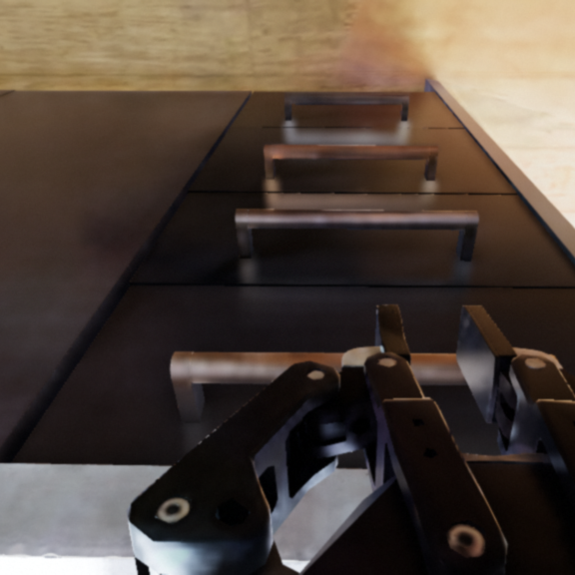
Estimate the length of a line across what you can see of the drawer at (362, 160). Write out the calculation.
True size ≈ 31.2 cm
Edges: (208, 160), (491, 161)
Size in the image = sqrt((491 - 208)^2 + (161 - 160)^2) = 283 px
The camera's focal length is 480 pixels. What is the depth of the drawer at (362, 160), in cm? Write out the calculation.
Distance = focal length * true size / size in the image = 480 * 31.2 / 283 = 52.9 cm
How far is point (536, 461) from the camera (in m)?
0.10
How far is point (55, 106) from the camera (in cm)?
74.6
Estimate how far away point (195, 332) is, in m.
0.29
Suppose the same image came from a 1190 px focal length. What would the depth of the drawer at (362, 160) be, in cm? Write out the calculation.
Distance = focal length * true size / size in the image = 1190 * 31.2 / 283 = 131.2 cm
